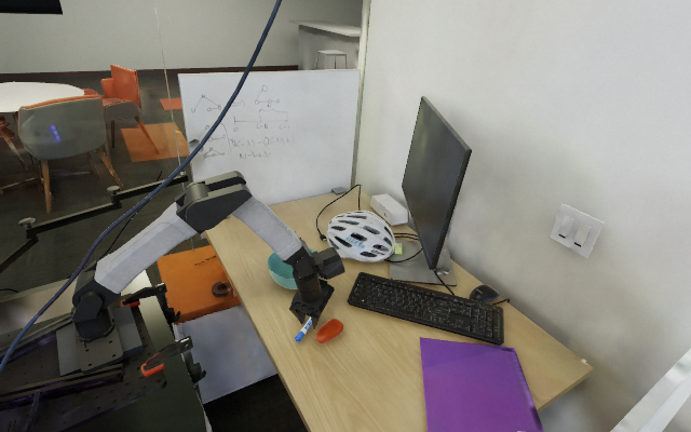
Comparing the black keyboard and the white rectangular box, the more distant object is the white rectangular box.
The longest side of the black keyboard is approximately 0.45 meters.
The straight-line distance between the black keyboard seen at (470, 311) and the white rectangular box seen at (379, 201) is 0.63 meters.
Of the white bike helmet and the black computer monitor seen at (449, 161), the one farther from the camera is the white bike helmet.
